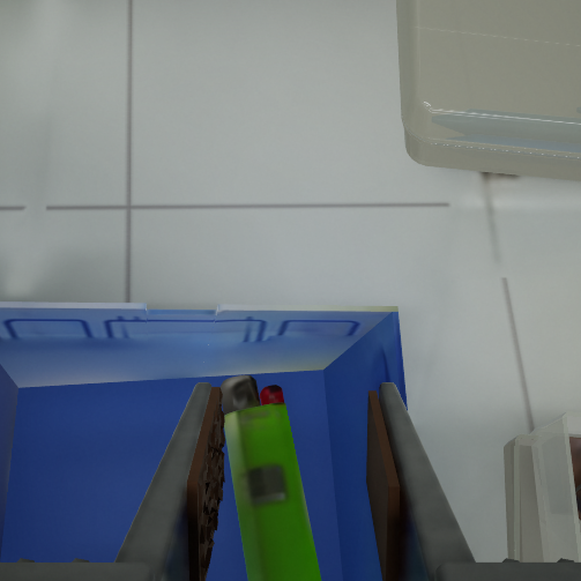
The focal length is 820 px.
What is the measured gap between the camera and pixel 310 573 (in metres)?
0.281

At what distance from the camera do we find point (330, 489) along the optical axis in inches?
12.02

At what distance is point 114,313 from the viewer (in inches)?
9.26

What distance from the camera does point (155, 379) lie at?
0.312 metres

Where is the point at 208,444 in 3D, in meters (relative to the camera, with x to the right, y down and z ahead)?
(-0.017, 0.032, 0.173)

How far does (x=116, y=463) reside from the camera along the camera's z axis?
0.300 metres

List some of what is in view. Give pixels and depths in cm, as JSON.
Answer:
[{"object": "clear rectangular tray", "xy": [526, 545], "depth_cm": 30.8}, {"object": "green lighter", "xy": [268, 548], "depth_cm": 28.2}]

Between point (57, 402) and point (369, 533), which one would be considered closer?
point (369, 533)

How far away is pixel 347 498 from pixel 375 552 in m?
0.036

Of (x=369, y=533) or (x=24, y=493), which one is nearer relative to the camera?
(x=369, y=533)

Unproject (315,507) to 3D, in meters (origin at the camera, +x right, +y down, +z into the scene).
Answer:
(0.009, 0.079, 0.302)

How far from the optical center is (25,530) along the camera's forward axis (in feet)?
0.945

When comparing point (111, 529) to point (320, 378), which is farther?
point (320, 378)

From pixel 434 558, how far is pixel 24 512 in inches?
7.93

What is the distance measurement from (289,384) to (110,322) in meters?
0.095

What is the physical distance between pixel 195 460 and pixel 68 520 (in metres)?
0.149

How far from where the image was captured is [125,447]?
302 millimetres

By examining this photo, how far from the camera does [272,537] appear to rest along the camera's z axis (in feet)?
0.931
